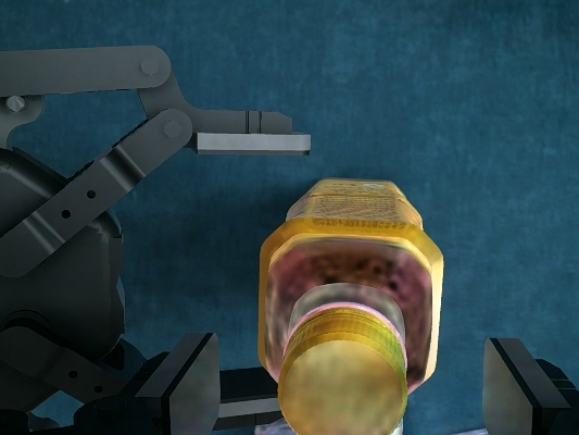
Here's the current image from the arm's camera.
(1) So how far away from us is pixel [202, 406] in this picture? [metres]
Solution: 0.133
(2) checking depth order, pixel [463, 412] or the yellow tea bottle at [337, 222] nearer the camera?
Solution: yellow tea bottle at [337, 222]
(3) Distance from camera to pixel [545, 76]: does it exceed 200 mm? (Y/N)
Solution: Y
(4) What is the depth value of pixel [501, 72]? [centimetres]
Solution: 31.2
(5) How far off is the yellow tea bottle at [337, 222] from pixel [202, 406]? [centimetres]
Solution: 8.2
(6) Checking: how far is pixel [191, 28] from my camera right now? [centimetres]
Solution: 32.7
